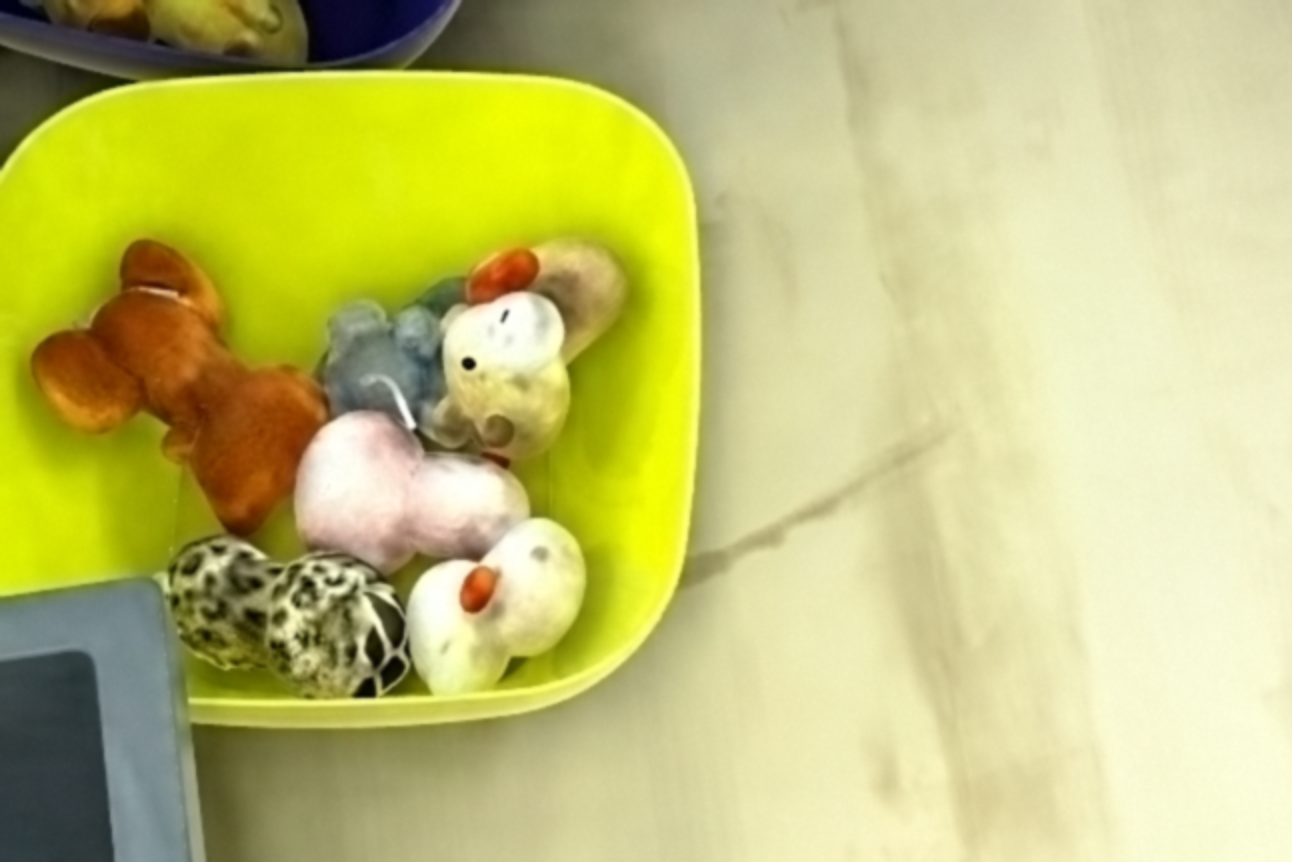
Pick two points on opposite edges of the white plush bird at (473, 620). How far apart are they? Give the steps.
Physical span ≈ 5.2 cm
Edges: (410, 652), (583, 566)
Span in the image = √((583 − 410)² + (652 − 566)²) = 193 px
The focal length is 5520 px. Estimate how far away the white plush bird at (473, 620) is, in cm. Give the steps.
Distance = focal length × physical span / span in the image = 5520 × 5.2 / 193 = 148.7 cm
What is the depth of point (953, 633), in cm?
151.3
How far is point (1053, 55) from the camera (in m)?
1.599
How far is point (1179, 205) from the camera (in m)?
1.573
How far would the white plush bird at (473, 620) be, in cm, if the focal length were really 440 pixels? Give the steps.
Distance = focal length × physical span / span in the image = 440 × 5.2 / 193 = 11.9 cm
